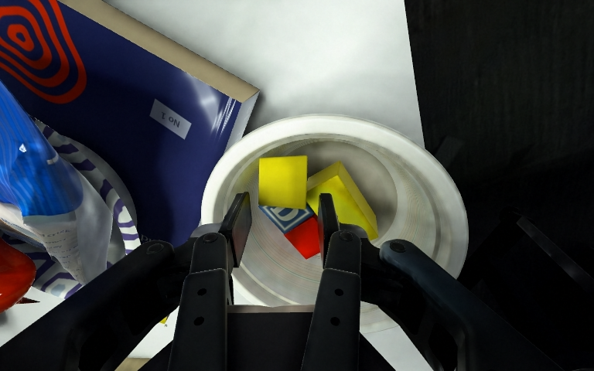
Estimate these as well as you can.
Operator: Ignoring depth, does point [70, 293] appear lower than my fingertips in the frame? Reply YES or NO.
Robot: YES
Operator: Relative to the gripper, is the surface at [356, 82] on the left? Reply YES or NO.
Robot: NO
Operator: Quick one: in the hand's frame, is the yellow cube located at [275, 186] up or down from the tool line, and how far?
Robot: 0.4 in up
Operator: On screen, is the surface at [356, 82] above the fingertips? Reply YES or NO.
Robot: YES
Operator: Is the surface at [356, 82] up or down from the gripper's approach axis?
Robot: up
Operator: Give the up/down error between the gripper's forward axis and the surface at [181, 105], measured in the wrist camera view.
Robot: 2.1 in up
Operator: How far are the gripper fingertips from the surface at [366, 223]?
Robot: ~2.5 in
